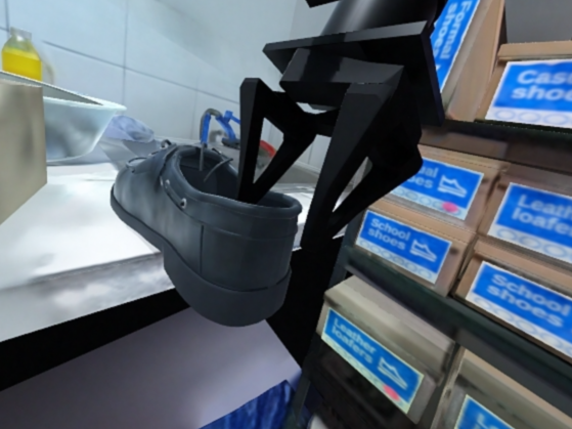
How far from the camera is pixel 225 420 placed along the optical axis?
51.2 centimetres

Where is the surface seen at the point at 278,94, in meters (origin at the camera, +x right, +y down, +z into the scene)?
(-0.004, -0.083, 0.153)

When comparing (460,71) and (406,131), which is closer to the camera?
(406,131)

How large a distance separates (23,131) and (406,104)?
30.0 centimetres

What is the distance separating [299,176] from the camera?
0.809 metres

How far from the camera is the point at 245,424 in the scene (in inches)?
21.05

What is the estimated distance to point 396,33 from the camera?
0.087 m

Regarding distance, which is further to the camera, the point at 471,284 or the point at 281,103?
the point at 471,284

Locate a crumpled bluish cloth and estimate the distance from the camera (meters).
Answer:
(114,130), 0.566 meters

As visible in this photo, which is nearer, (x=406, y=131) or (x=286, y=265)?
(x=406, y=131)

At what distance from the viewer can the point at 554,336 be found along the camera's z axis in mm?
269

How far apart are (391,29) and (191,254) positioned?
0.516ft

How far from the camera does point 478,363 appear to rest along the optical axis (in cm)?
30.4

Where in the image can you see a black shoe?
[211,254]

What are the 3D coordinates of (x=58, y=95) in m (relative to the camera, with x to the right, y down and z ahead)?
(-0.296, -0.160, 0.308)

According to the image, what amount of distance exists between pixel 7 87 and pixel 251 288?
235 millimetres

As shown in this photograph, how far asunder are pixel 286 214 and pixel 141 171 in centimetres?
15.5

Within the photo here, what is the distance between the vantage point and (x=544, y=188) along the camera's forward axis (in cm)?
25.3

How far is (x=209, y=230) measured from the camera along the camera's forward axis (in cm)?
14.4
